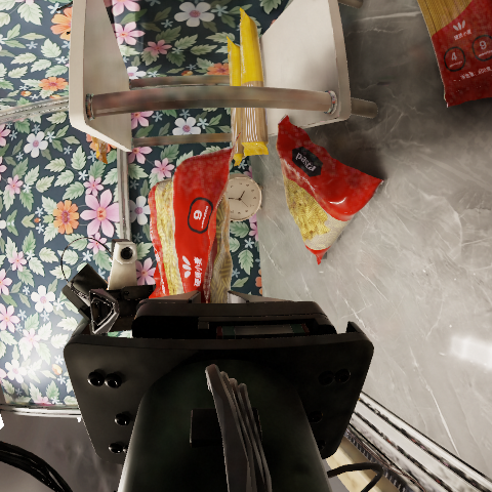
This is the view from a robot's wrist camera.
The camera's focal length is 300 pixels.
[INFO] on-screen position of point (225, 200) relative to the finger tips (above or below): above
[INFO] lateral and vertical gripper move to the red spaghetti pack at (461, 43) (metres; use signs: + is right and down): 0.205, -0.208
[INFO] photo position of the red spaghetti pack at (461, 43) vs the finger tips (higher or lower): higher
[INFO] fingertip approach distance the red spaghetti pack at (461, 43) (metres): 0.005
